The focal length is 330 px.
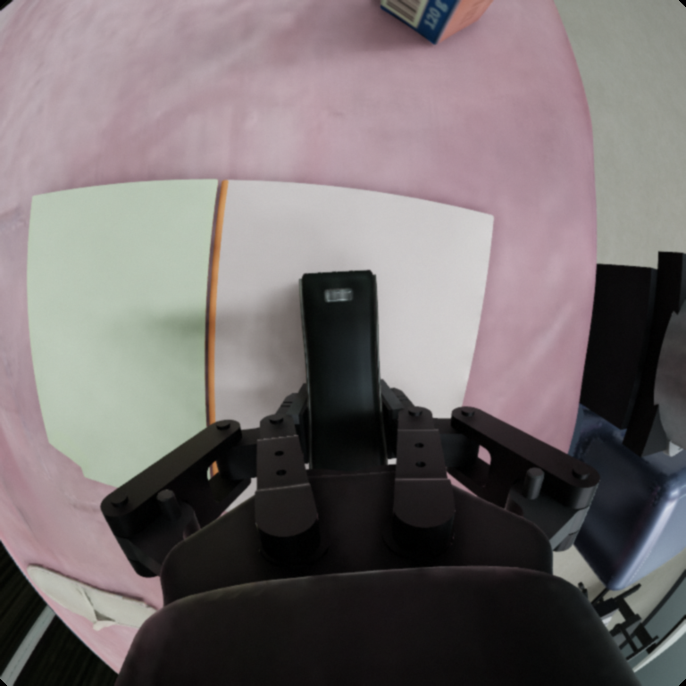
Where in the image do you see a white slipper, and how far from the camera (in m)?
[76,601], 0.246 m

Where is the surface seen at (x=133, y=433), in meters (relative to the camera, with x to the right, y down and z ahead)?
(-0.139, 0.060, 0.184)

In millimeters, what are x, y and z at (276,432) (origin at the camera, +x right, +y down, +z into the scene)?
(-22, 29, 104)

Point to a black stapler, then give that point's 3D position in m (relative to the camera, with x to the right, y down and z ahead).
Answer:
(356, 433), at (0.005, 0.034, 0.121)

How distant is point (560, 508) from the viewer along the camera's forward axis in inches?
2.55

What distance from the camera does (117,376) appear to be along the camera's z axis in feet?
0.573

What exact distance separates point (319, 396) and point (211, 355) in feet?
0.286

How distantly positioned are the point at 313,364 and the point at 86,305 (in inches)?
6.25

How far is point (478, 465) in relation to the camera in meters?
0.108

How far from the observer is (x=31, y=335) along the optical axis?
16.3 centimetres

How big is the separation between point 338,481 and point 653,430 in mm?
282

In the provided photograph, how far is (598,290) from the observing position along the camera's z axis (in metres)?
0.249

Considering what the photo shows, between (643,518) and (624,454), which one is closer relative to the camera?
(643,518)

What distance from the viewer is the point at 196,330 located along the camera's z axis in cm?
17.2

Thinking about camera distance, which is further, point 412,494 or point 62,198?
point 62,198

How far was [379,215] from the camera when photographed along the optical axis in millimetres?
162

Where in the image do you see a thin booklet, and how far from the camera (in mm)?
(125, 374), 175 mm

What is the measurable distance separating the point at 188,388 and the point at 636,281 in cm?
34.6

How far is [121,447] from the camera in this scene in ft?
0.610

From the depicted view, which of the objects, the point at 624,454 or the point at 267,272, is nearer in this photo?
the point at 267,272
